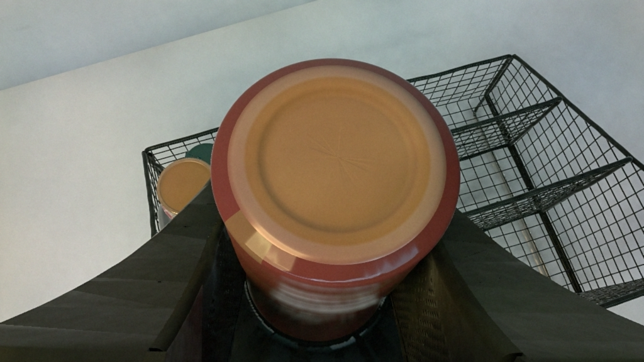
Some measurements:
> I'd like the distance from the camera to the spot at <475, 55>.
0.64 m
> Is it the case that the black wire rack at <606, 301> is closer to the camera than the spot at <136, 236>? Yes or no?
yes
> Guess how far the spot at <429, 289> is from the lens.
0.09 m
